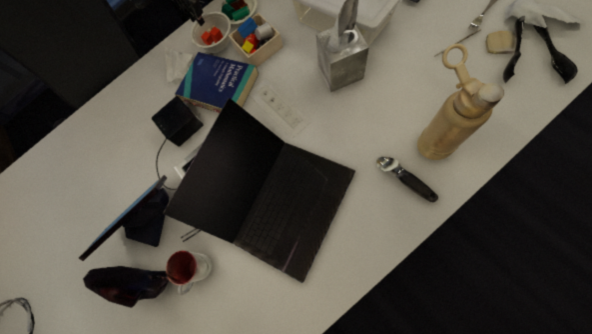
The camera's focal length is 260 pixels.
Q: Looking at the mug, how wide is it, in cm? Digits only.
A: 10.9
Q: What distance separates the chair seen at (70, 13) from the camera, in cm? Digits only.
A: 102.0
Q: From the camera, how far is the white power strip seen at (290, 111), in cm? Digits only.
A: 85.4
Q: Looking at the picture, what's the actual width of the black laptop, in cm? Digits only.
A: 40.4
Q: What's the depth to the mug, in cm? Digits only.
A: 74.9
